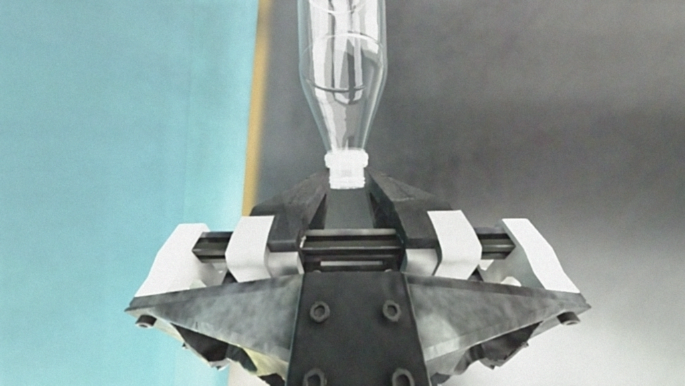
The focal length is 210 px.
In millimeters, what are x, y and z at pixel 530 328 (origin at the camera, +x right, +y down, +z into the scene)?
(60, 43, 67)

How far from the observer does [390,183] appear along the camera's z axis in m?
0.115

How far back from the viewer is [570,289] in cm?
7.0

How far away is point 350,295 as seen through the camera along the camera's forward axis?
2.00 inches

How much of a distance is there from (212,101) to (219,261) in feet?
0.769

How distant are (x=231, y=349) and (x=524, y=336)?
98 millimetres

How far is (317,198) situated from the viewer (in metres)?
0.112

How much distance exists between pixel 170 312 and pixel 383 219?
0.344 ft

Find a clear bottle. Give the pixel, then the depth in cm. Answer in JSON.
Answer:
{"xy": [348, 66], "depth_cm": 12.9}

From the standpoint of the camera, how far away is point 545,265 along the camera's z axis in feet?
0.250

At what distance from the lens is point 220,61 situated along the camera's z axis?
250mm

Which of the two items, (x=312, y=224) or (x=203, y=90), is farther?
(x=203, y=90)

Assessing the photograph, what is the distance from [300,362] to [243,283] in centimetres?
3.2

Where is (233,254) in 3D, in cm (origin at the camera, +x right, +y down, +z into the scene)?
(-3.9, 2.2, 7.5)

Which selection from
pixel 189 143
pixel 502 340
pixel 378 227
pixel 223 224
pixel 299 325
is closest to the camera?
pixel 299 325

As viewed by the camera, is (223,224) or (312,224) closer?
(312,224)

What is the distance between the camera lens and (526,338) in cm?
6.6

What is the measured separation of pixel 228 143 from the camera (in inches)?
10.63
